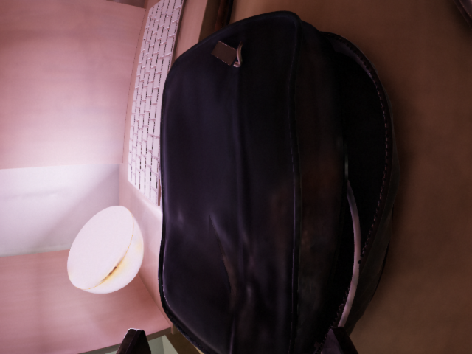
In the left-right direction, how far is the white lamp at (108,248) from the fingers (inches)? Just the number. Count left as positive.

+6.9

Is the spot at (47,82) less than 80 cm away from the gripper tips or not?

Yes

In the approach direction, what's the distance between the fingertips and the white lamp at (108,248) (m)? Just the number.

0.172

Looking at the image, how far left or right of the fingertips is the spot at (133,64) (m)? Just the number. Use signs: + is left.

+0.182

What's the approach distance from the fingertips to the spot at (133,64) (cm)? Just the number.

28.1

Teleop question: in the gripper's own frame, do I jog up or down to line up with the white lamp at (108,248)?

down

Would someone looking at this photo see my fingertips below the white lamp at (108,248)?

Yes

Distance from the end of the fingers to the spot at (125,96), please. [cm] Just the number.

39.6

